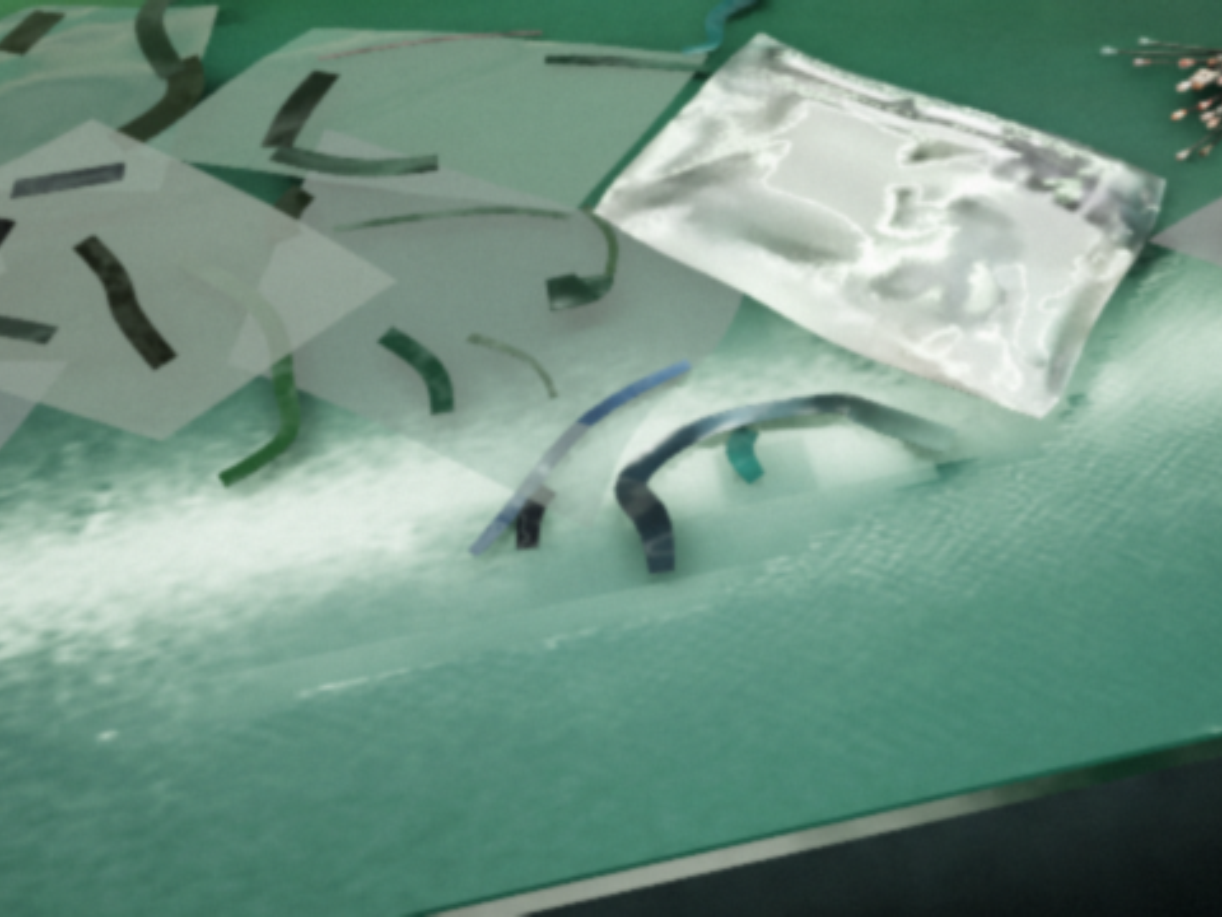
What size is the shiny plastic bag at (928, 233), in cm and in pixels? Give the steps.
Physical size: about 14.4 cm
Edge pixels: (657, 135), (1106, 298)
Apparent size = sqrt((1106 - 657)^2 + (298 - 135)^2) = 478 px
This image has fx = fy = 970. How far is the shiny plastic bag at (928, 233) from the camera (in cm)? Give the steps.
Distance from the camera = focal length * physical size / apparent size = 970 * 14.4 / 478 = 29.2 cm
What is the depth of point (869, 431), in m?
0.26
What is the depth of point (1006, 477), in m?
0.25
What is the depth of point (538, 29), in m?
0.35
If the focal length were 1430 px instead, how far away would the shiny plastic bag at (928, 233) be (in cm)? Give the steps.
Distance from the camera = focal length * physical size / apparent size = 1430 * 14.4 / 478 = 43.1 cm
